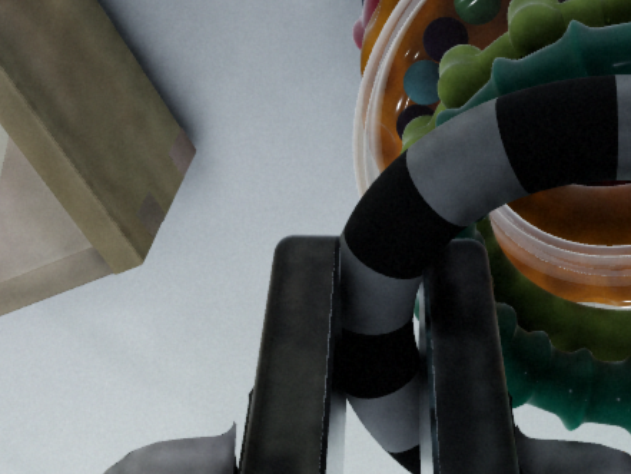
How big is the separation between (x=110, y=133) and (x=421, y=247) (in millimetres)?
149

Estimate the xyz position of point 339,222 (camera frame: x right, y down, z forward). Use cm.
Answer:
(0.7, -0.4, 27.7)

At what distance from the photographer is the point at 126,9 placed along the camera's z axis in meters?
0.250

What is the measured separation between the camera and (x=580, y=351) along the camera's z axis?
14.3cm

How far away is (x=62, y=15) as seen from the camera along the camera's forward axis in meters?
0.229

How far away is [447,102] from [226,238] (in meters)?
0.165

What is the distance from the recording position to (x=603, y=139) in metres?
0.085

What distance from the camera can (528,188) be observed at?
3.55 inches

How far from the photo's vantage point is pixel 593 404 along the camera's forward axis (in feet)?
0.454

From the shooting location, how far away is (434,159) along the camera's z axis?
9.2 cm

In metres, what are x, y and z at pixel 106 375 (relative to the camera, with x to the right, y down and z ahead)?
(-0.065, 0.044, 0.324)

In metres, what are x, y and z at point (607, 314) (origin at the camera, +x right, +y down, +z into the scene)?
(0.044, 0.012, 0.150)

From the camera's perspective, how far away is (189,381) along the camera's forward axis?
32.0 cm

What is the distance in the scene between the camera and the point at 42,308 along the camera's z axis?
1.020 ft

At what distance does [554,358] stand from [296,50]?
13.3 centimetres
